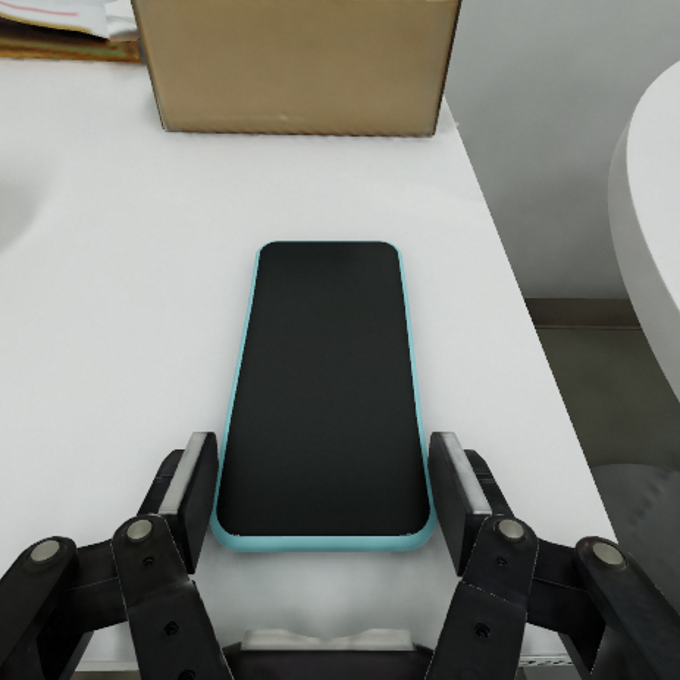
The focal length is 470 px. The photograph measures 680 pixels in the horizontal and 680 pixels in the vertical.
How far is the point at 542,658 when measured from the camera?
0.135 m

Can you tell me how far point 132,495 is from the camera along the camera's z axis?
0.501ft

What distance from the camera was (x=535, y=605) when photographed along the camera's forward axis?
105 millimetres

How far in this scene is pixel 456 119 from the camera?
2.648 ft

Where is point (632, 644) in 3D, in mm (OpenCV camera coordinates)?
(52, 54, 86)

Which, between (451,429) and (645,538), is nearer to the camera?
(451,429)

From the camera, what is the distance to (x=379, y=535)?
139 mm

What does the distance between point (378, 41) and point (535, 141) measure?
26.93 inches

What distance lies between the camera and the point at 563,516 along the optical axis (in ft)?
0.513

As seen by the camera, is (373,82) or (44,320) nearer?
(44,320)

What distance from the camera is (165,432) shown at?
0.168m

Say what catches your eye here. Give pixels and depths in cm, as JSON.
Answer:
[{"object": "large brown cardboard box", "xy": [395, 12], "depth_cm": 25.8}, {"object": "phone", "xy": [291, 463], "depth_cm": 15.2}]

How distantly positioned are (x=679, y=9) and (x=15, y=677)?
3.234 ft

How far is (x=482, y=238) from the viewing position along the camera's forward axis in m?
0.249

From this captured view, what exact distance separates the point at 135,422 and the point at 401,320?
0.111 m

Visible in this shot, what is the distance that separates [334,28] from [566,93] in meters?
0.678

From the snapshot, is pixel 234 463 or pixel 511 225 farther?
pixel 511 225

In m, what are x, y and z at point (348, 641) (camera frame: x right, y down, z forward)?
(0.001, 0.055, 0.085)
